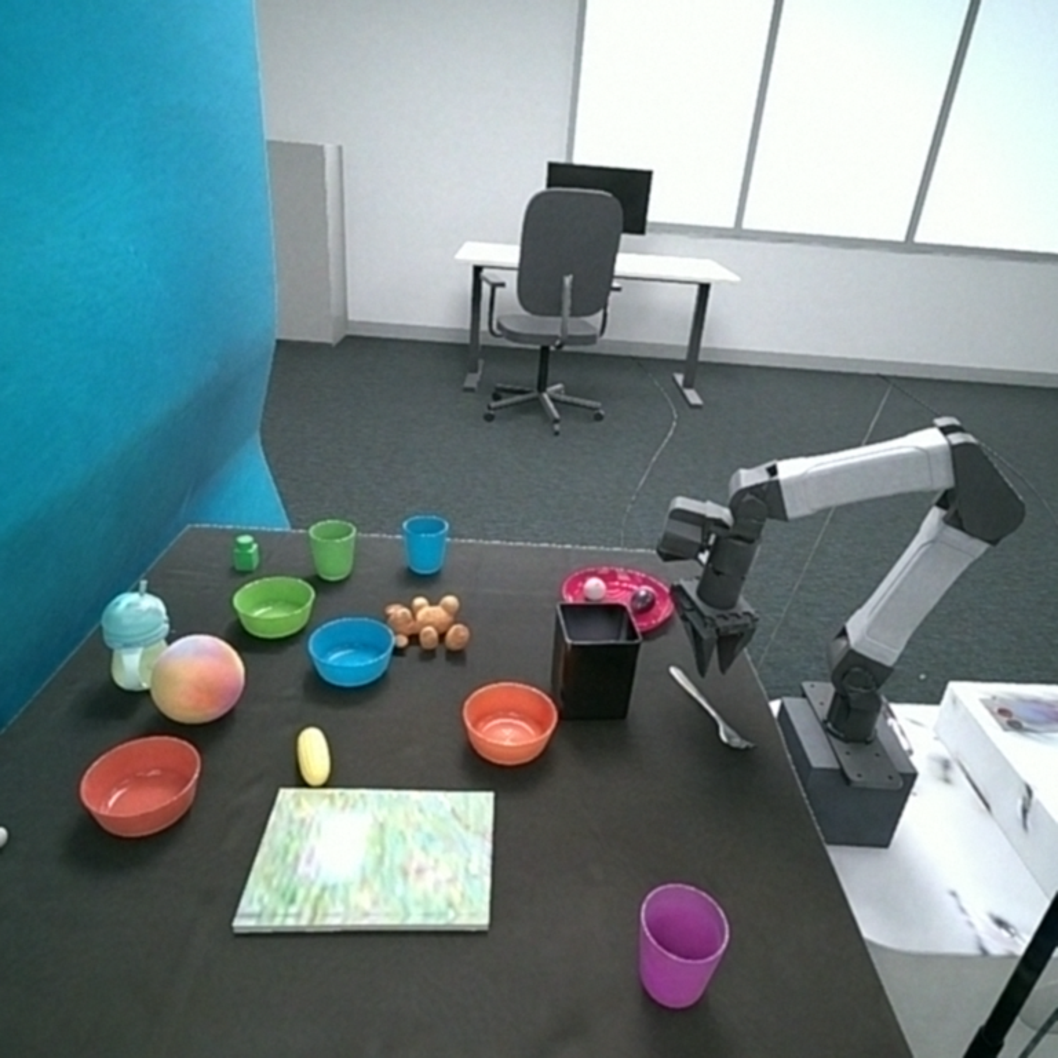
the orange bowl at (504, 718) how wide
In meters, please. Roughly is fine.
approximately 0.11 m
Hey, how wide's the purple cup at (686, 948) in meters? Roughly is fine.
approximately 0.07 m
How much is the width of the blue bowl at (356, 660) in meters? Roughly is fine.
approximately 0.12 m
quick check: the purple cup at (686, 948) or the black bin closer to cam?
the purple cup
